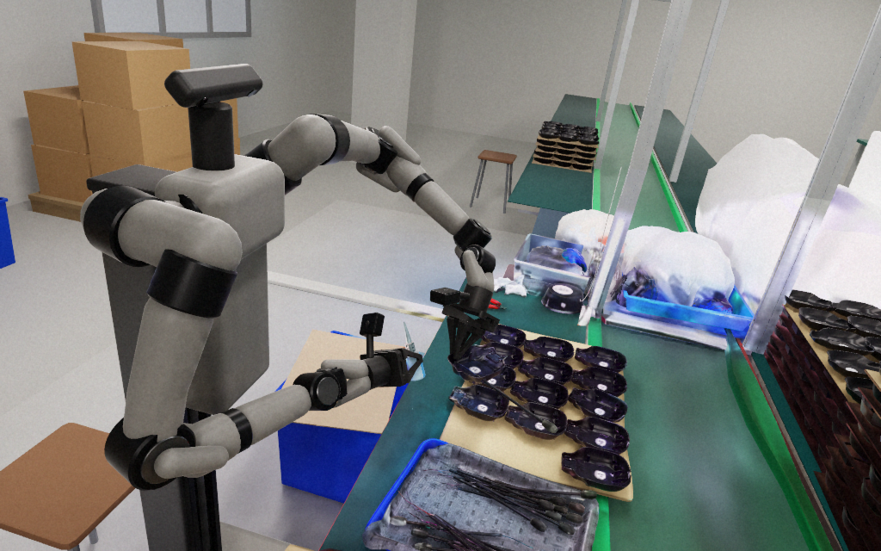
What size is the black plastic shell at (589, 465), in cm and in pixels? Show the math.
True size: about 12.9 cm
Opposite edges: (561, 458), (631, 477)
Size in pixels = sqrt((631 - 561)^2 + (477 - 458)^2) = 73 px
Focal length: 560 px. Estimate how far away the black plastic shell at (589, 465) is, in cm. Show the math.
Depth = focal length * true size / size in pixels = 560 * 12.9 / 73 = 99.0 cm
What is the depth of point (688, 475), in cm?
114.3
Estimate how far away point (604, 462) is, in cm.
108.8
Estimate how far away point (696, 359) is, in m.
1.56
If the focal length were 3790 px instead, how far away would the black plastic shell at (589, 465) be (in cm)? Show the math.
Depth = focal length * true size / size in pixels = 3790 * 12.9 / 73 = 669.7 cm
